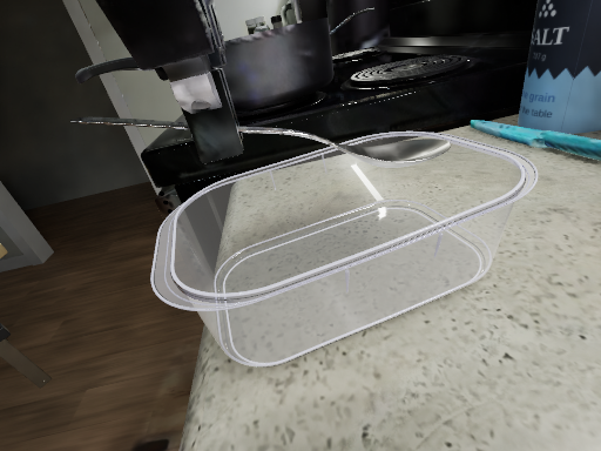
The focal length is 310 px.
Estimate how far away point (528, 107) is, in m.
0.330
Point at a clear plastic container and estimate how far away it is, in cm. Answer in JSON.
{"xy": [284, 237], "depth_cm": 24.5}
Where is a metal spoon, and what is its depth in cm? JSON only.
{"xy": [375, 155], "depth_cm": 18.7}
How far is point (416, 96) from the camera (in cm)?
36.2
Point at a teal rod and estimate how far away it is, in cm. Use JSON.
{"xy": [558, 141], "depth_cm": 27.9}
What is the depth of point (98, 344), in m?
1.408
